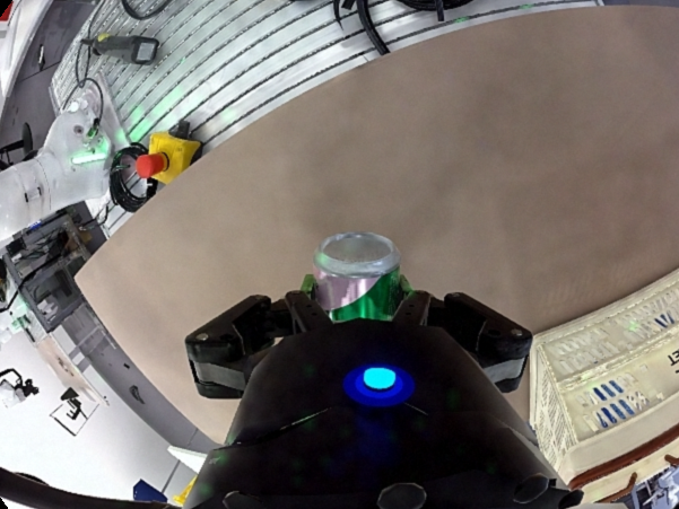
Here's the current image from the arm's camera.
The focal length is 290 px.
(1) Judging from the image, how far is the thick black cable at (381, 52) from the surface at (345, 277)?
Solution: 29.8 centimetres
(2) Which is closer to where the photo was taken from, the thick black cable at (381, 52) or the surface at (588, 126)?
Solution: the surface at (588, 126)
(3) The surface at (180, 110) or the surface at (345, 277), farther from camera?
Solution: the surface at (180, 110)
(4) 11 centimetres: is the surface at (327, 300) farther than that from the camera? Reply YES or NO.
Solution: YES
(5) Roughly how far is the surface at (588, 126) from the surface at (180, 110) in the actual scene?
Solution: 55.1 centimetres
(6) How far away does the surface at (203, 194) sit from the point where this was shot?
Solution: 31.2 centimetres
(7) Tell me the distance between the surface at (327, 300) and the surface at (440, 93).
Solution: 20.2 centimetres
